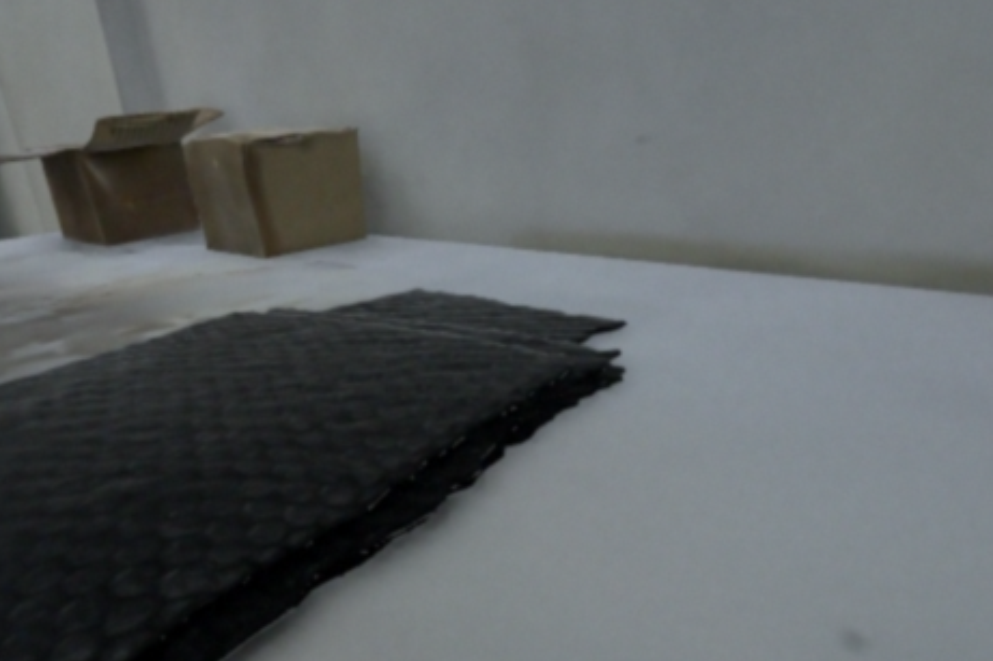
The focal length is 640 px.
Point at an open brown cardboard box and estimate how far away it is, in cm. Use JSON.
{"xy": [98, 201], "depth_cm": 70.2}
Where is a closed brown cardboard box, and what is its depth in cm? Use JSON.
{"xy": [246, 214], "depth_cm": 58.2}
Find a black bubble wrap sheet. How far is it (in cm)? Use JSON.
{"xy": [164, 459], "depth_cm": 20.2}
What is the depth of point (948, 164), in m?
0.355
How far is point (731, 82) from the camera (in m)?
0.415
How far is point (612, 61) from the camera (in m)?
0.462
